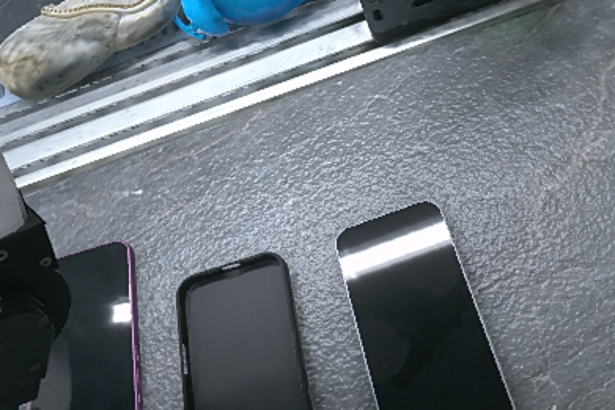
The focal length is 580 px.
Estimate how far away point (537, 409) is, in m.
0.312
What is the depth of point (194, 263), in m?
0.392
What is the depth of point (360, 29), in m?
0.442
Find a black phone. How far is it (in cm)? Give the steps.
Location: (417, 297)
Endpoints: (362, 352), (481, 312)
Size in pixels = sqrt((481 - 362)**2 + (352 - 312)**2) = 126 px
Real size ~ 7.2 cm
Distance = focal length * real size / size in pixels = 580 * 7.2 / 126 = 33.1 cm
